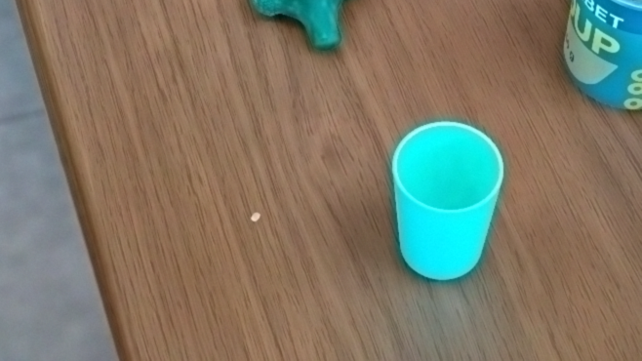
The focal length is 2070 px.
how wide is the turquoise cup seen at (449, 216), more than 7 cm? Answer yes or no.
no
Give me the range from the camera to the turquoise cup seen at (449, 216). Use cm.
89.1
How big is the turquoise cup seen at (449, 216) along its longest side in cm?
7.4
